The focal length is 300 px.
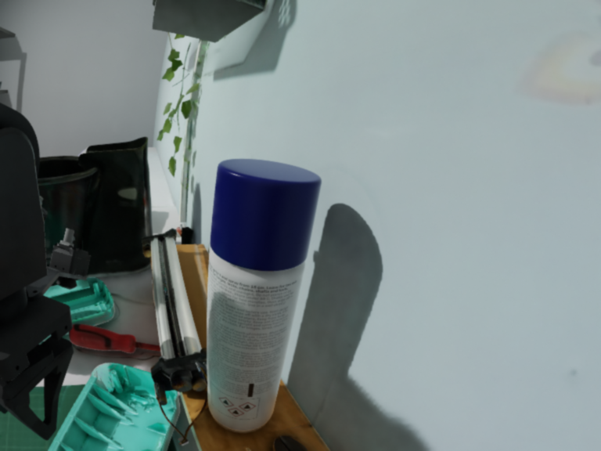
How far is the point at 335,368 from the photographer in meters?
0.198

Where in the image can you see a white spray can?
(246, 305)

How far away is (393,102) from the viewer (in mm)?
148

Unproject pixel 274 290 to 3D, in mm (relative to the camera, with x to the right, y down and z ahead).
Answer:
(-14, 34, 155)

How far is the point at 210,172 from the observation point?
0.473 meters

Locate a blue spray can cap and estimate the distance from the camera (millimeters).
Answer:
(271, 192), 134 millimeters

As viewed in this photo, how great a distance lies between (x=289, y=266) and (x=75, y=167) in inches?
21.71

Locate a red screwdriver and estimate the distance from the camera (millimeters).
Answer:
[81,333], 294 millimeters

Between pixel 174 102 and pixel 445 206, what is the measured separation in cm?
107.9

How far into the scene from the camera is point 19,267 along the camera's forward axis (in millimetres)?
105

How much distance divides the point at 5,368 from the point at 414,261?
8.09 inches

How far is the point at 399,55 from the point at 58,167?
0.618 metres

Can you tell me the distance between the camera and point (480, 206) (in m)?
0.110

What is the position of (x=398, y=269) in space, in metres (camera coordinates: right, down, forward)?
(0.051, 0.023, 0.150)

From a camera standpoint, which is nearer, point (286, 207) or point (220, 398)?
point (286, 207)

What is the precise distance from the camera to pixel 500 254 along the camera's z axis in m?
0.102

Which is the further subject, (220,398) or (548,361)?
(220,398)

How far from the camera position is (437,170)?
5.04 inches

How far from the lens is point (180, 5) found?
0.270 metres

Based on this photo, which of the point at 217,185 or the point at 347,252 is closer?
the point at 217,185
